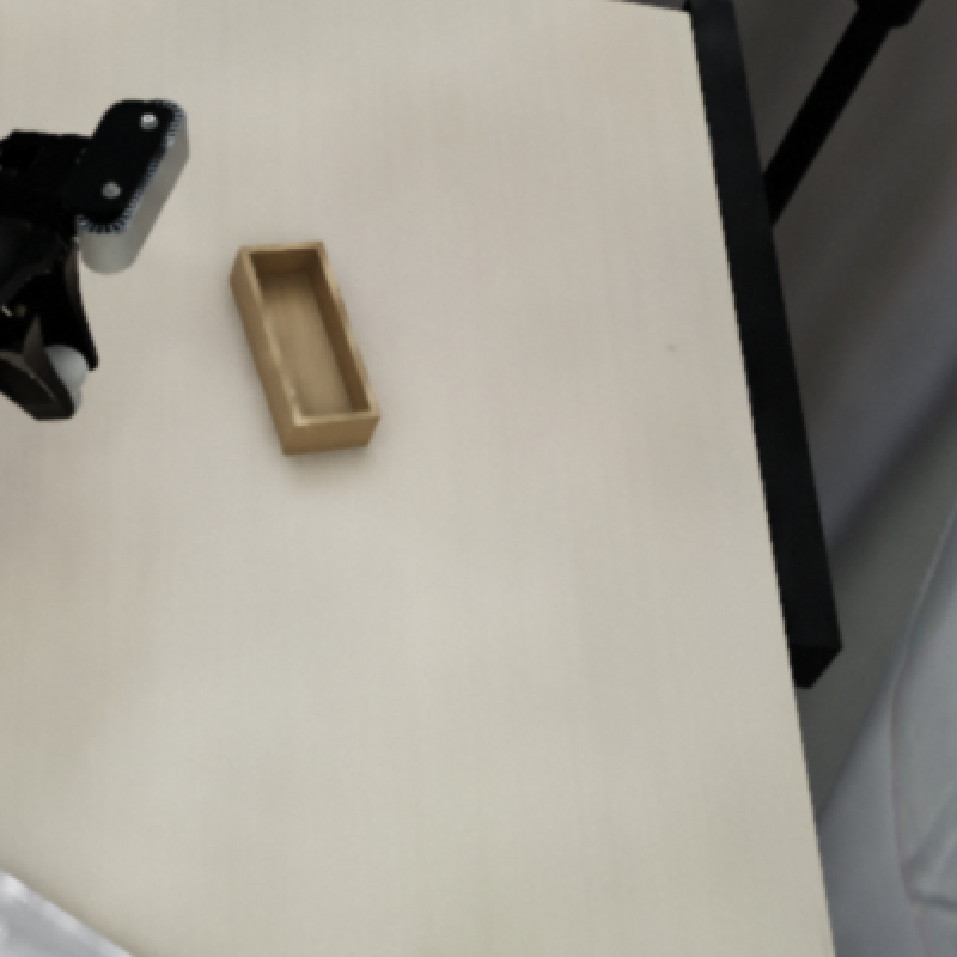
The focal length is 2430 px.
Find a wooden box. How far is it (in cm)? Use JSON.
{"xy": [328, 395], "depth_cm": 129.1}
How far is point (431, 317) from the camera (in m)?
1.354
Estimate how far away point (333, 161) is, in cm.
139.8
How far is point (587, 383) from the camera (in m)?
1.362
